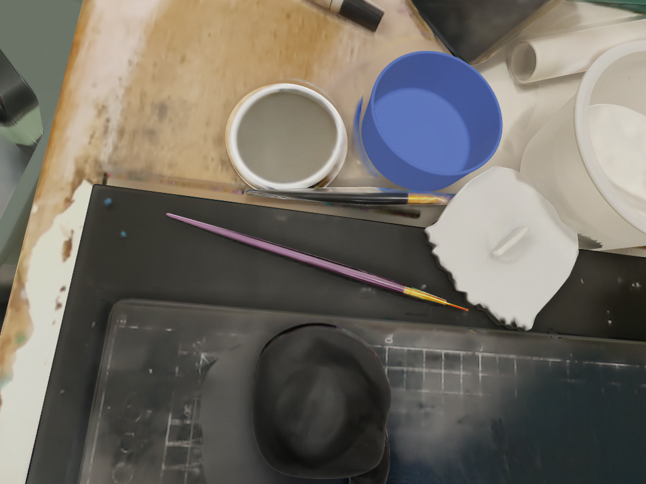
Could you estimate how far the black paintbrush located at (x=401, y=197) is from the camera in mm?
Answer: around 252 millimetres
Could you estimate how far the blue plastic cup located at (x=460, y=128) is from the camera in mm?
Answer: around 277 millimetres
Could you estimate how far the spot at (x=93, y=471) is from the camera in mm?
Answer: around 185 millimetres
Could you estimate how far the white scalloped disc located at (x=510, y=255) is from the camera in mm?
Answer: around 235 millimetres
